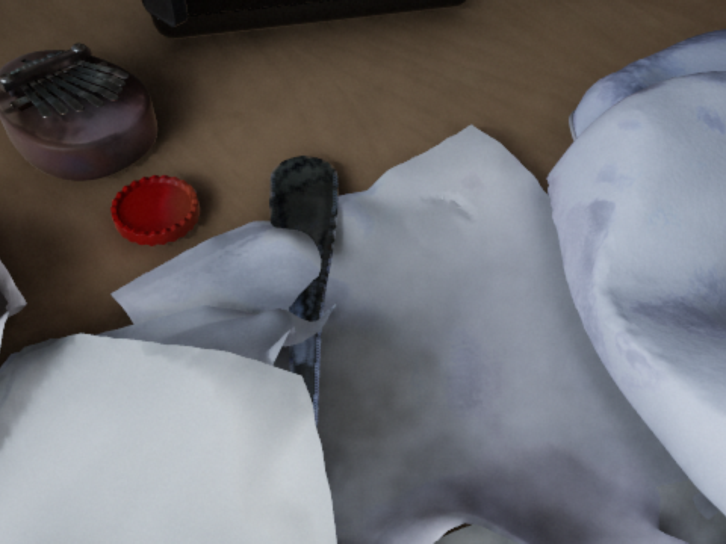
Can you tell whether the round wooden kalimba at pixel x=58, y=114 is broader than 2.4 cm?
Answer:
Yes
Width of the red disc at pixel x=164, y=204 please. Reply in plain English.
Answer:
The span of the red disc at pixel x=164, y=204 from edge to edge is 3.1 cm.
